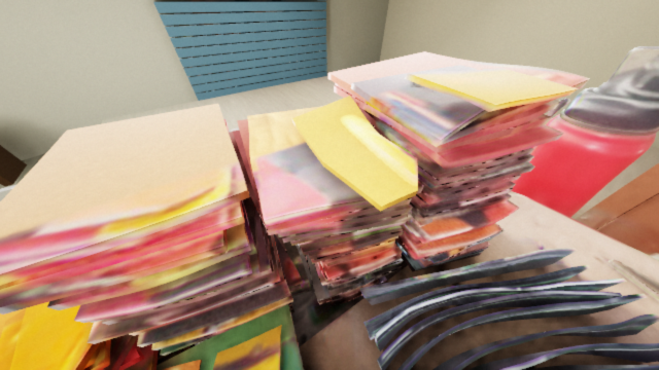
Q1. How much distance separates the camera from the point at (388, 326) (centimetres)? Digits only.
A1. 11.2

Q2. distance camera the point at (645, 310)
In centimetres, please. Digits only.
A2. 14.1

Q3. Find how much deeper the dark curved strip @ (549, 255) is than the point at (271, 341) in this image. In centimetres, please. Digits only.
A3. 3.4

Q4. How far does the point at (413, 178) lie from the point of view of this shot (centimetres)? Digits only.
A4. 6.5

